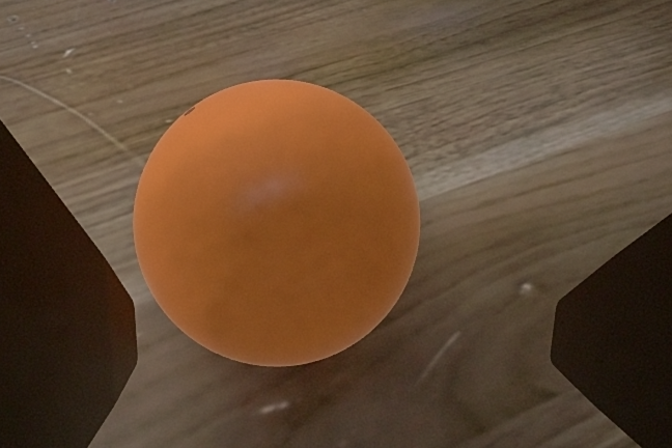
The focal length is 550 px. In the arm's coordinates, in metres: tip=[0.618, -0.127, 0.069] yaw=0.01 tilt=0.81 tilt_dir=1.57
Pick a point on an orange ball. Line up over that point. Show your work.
Orange ball: pixel (259, 192)
Spot straight below the gripper: (316, 424)
Offset right in the image ≈ -0.016 m
Offset up in the image ≈ 0.028 m
Image right, in the arm's axes = (cos(yaw), sin(yaw)) = (cos(0.01), sin(0.01)) = (1.000, 0.010)
Image up, in the arm's axes = (-sin(yaw), cos(yaw)) = (-0.010, 1.000)
Move = offset right × image right + offset up × image up = -0.016 × (1.000, 0.010) + 0.028 × (-0.010, 1.000) = (-0.016, 0.028) m
New position = tip + move = (0.618, -0.127) + (-0.016, 0.028) = (0.602, -0.099) m
Length of the move = √((-0.016)² + 0.028²) = 0.032 m
Lined up before the move (within 0.02 m)? 0.032 ≥ 0.02, so no
